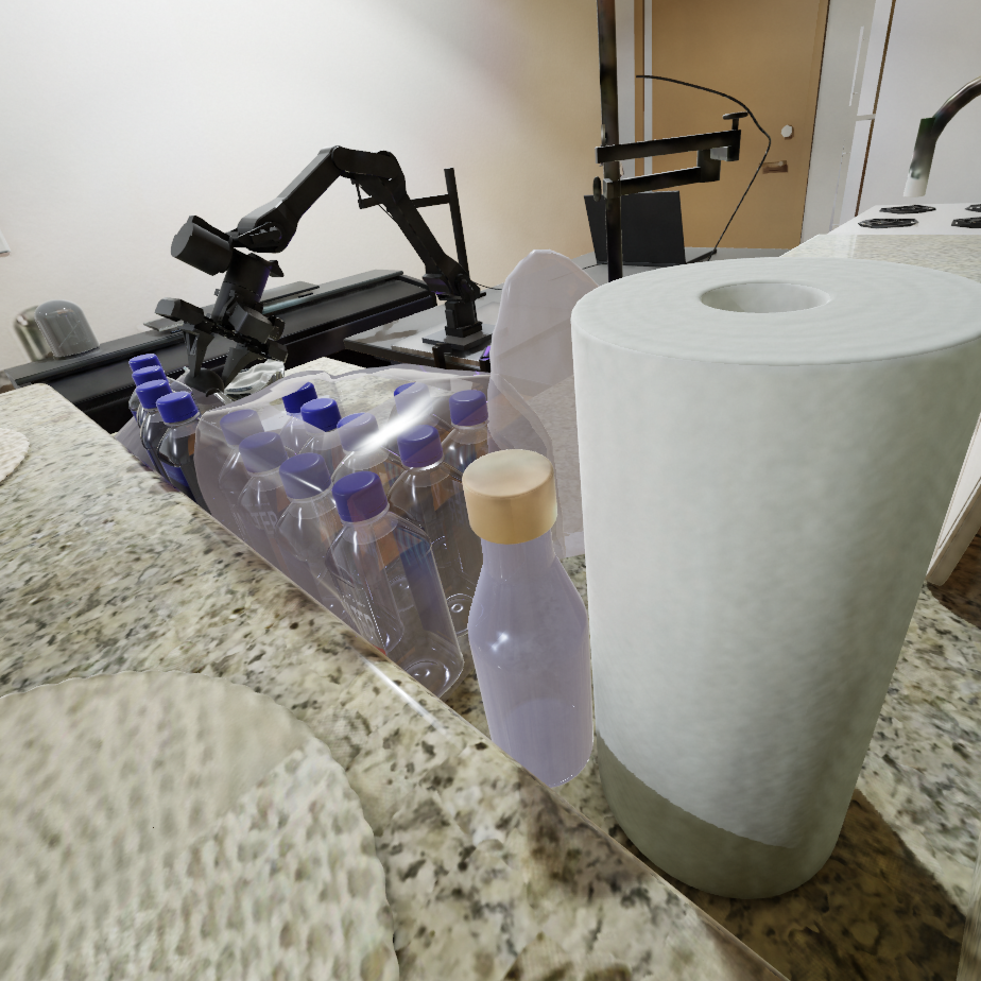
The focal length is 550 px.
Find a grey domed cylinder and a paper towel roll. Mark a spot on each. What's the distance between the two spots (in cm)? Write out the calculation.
Grey domed cylinder: pixel (56, 321), depth ~ 162.8 cm
Paper towel roll: pixel (843, 377), depth ~ 14.3 cm
Gap across the image ~ 150.3 cm
Depth gap = 162.8 - 14.3 = 148.5 cm
Straight-line distance = sqrt(gap across the image**2 + depth gap**2) = sqrt(150.3**2 + 148.5**2) = 211.3 cm
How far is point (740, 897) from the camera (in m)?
0.282
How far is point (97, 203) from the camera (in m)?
1.747
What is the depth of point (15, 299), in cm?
166.2
